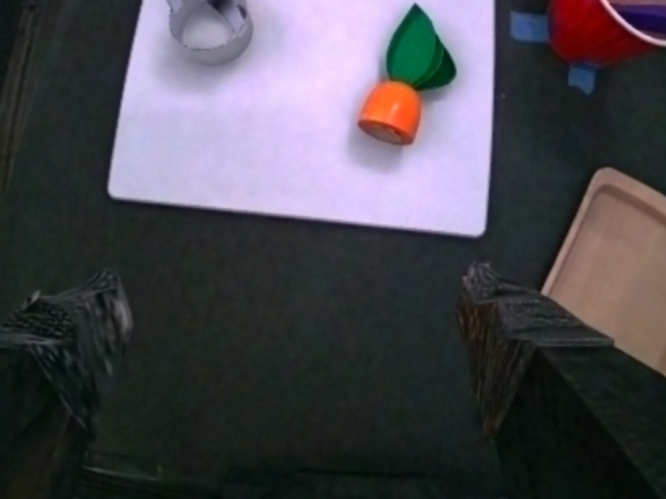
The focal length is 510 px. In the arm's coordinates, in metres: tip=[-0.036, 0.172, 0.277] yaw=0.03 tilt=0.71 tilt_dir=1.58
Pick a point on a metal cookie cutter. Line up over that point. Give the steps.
Metal cookie cutter: pixel (179, 15)
Spot straight below the gripper: (315, 252)
Error right in the picture ≈ -0.099 m
Error up in the picture ≈ 0.170 m
Picture right, in the arm's axes = (cos(yaw), sin(yaw)) = (cos(0.03), sin(0.03)) = (1.000, 0.030)
Picture up, in the arm's axes = (-sin(yaw), cos(yaw)) = (-0.030, 1.000)
Move = error right * picture right + error up * picture up = -0.099 * (1.000, 0.030) + 0.170 * (-0.030, 1.000) = (-0.104, 0.167) m
Goal = tip + move = (-0.036, 0.172) + (-0.104, 0.167) = (-0.140, 0.339) m
Distance to move = sqrt((-0.104)^2 + 0.167^2) = 0.197 m
Already lined up (within 0.02 m)? 0.197 >= 0.02, so no
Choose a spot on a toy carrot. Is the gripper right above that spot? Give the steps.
Toy carrot: pixel (419, 52)
Spot straight below the gripper: (315, 252)
Error right in the picture ≈ 0.071 m
Error up in the picture ≈ 0.135 m
Picture right, in the arm's axes = (cos(yaw), sin(yaw)) = (cos(0.03), sin(0.03)) = (1.000, 0.030)
Picture up, in the arm's axes = (-sin(yaw), cos(yaw)) = (-0.030, 1.000)
Move = error right * picture right + error up * picture up = 0.071 * (1.000, 0.030) + 0.135 * (-0.030, 1.000) = (0.067, 0.137) m
Goal = tip + move = (-0.036, 0.172) + (0.067, 0.137) = (0.031, 0.309) m
Distance to move = sqrt(0.067^2 + 0.137^2) = 0.153 m
Lined up (within 0.02 m)? 0.153 >= 0.02, so no
